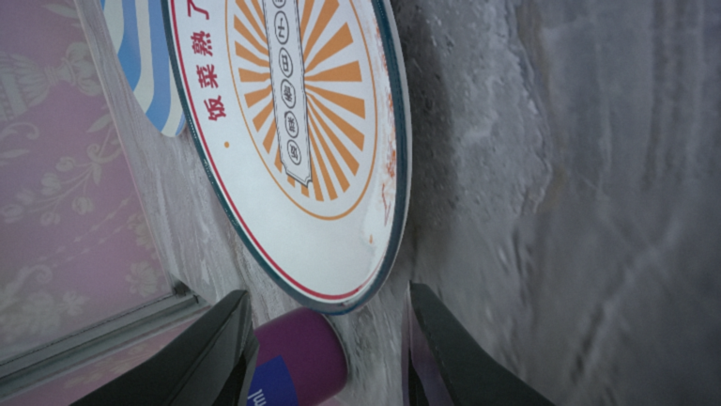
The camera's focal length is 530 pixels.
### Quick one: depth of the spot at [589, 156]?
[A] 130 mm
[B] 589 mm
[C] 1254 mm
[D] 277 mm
A

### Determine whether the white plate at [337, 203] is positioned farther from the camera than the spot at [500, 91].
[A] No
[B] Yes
B

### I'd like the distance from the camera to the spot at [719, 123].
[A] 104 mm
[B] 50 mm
A

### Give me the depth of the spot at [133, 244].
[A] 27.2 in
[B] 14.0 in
A

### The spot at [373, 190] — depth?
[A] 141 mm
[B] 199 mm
B

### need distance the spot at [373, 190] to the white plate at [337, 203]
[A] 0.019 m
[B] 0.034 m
B

